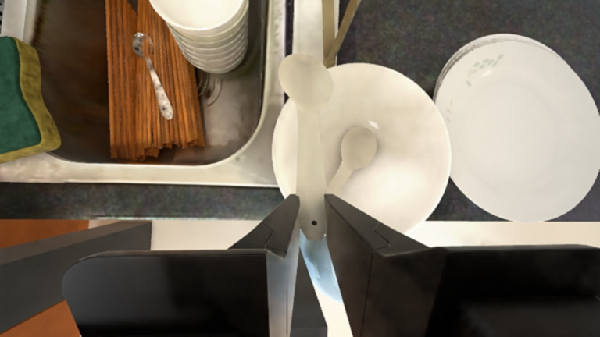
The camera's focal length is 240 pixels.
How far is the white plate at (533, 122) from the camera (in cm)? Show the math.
True size ≈ 19.9 cm
Opposite edges: (503, 41), (539, 221)
Apparent size = √((539 − 503)² + (221 − 41)²) = 184 px
Distance from the camera = focal length × true size ÷ apparent size = 240 × 19.9 ÷ 184 = 26.0 cm
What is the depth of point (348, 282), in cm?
7.5
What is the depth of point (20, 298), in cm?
52.7
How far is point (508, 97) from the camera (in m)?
0.276
